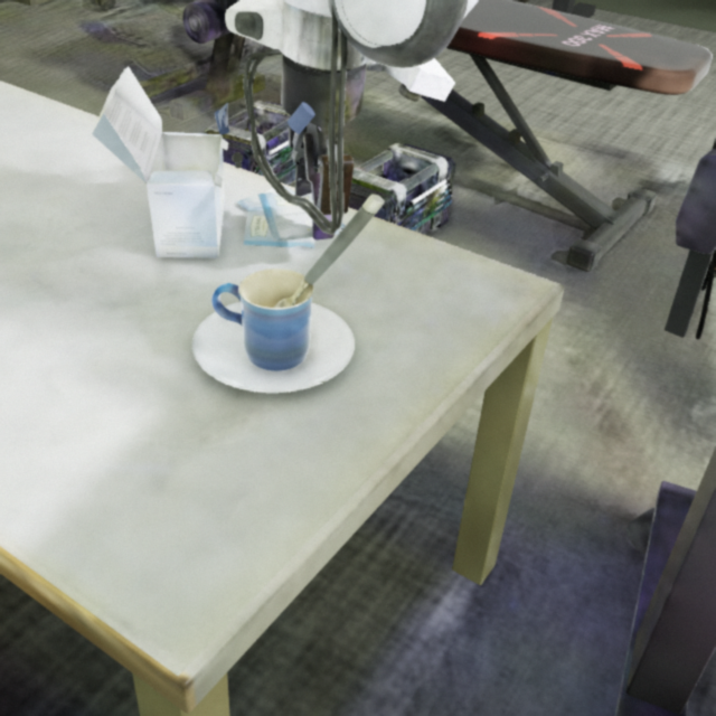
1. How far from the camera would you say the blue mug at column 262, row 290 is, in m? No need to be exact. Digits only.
0.7
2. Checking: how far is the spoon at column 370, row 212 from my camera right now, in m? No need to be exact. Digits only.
0.7
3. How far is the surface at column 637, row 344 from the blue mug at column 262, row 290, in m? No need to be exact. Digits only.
1.0
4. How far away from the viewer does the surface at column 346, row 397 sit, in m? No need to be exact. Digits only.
0.7
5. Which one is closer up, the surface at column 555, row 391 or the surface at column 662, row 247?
surface at column 555, row 391
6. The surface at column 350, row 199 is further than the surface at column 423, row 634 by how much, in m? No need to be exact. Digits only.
0.6
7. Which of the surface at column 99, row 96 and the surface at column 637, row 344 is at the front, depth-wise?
surface at column 637, row 344
